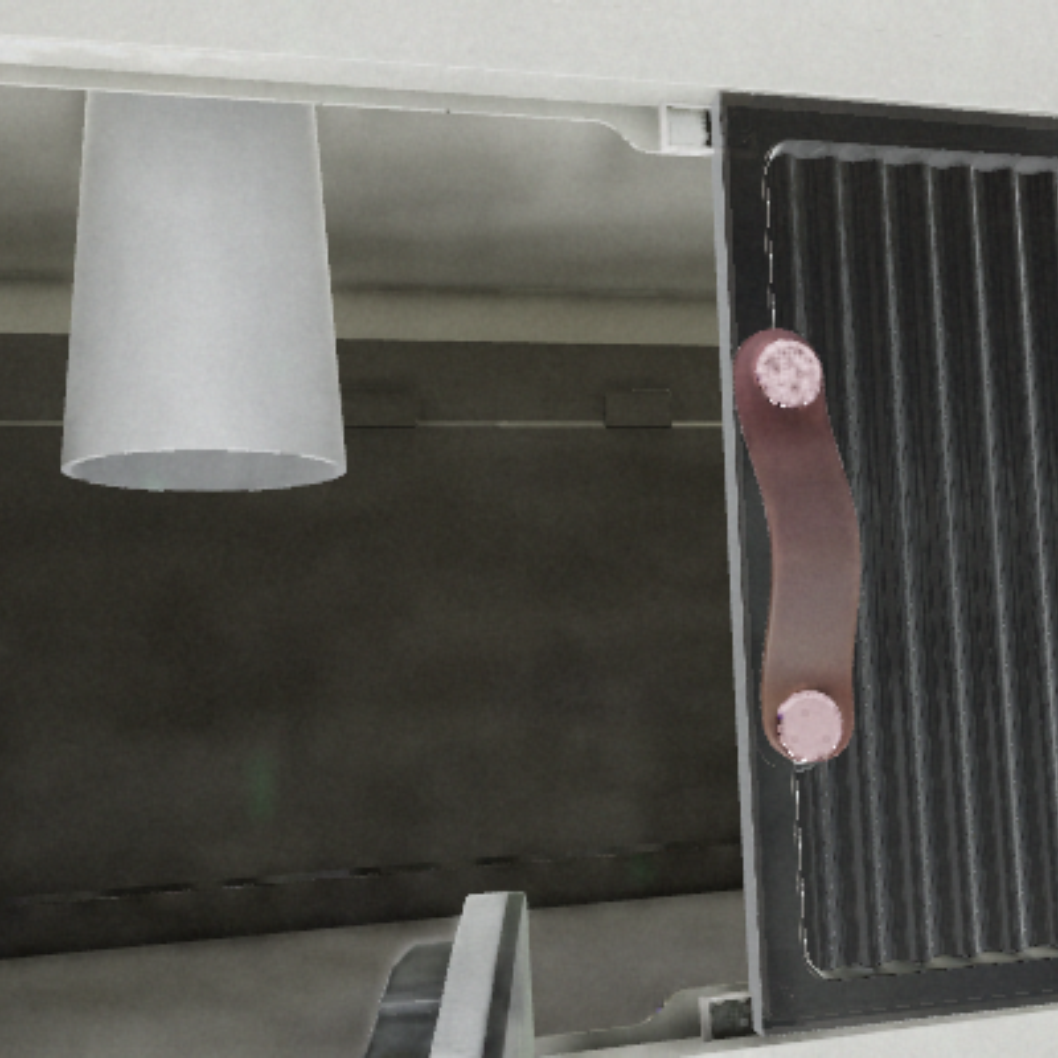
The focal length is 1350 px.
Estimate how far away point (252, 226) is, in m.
0.312
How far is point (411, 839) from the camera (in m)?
0.543
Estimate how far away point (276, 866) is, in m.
0.529
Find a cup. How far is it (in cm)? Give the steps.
Position in the image: (239, 353)
Edge pixels: (74, 287), (330, 303)
Size in the image = √((330 - 74)² + (303 - 287)²) = 256 px
Physical size ≈ 5.8 cm
Depth = focal length · physical size / size in the image = 1350 · 5.8 / 256 = 30.6 cm
